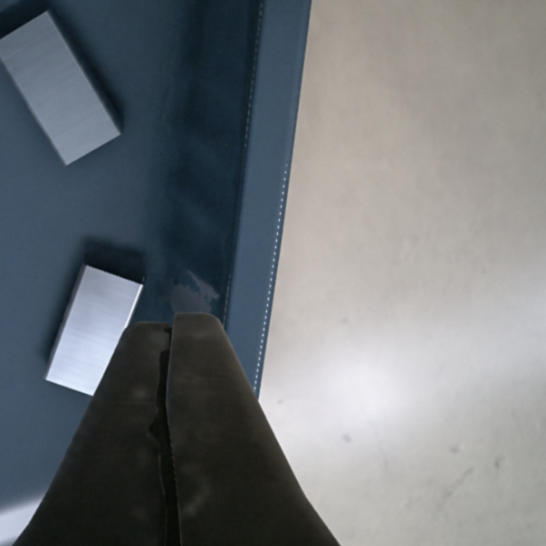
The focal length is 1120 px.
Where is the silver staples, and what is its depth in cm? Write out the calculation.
Location: (71, 91)
Opposite edges: (21, 26), (96, 148)
Apparent size = √((96 - 21)² + (148 - 26)²) = 143 px
Actual size ≈ 2.6 cm
Depth = focal length · actual size / apparent size = 1120 · 2.6 / 143 = 20.4 cm
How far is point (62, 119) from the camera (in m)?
0.206
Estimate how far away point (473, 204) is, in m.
0.223
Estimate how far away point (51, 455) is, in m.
0.241
